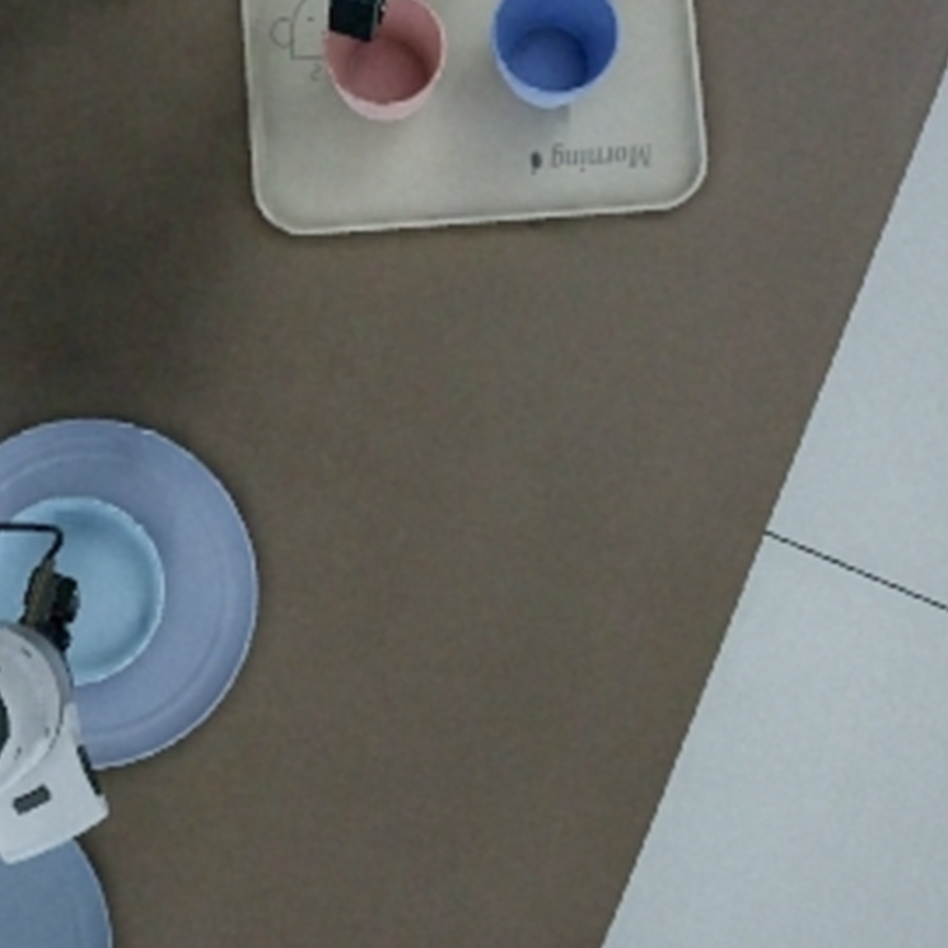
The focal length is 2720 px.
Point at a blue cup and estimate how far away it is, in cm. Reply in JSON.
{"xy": [554, 8], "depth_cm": 181.3}
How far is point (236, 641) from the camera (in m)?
1.785
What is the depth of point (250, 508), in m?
1.809
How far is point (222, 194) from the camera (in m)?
1.847
